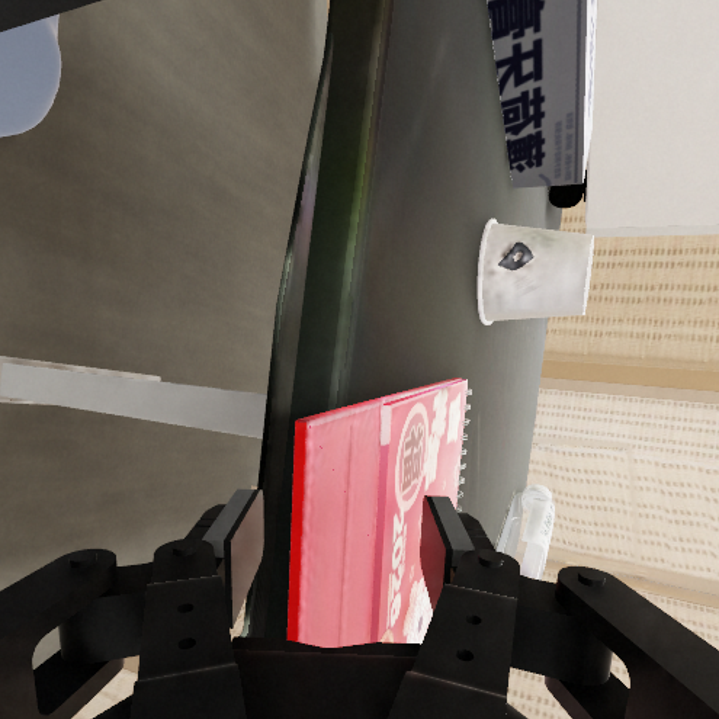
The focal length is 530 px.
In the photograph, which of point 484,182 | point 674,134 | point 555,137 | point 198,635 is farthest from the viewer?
point 674,134

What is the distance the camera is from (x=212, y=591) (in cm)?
8.1

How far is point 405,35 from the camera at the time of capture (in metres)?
0.24

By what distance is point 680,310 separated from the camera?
1.17 metres

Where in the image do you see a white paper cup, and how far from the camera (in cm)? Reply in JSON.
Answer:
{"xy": [513, 281], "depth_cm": 38.4}

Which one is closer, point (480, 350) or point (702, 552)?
point (480, 350)

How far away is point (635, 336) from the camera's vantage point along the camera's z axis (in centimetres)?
119.3

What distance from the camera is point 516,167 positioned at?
1.493ft

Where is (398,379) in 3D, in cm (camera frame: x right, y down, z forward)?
(1.9, 1.2, 26.3)

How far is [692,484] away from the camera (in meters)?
1.06

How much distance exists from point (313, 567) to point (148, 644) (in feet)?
0.40

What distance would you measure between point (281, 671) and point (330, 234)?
0.17 metres

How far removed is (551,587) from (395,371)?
160 millimetres

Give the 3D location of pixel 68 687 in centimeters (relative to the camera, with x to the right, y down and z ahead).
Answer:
(-5.4, 6.1, 8.9)

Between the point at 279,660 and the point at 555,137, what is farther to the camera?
the point at 555,137

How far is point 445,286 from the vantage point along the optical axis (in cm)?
32.2

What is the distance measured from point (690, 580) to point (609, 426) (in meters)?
0.34

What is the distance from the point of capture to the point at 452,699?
56 mm
